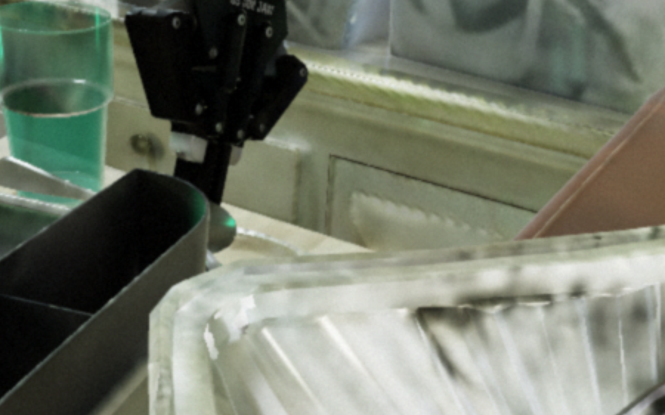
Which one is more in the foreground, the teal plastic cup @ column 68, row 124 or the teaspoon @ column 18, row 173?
the teaspoon
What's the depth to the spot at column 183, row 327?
0.200 m
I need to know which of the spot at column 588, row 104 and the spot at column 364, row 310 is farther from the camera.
the spot at column 588, row 104
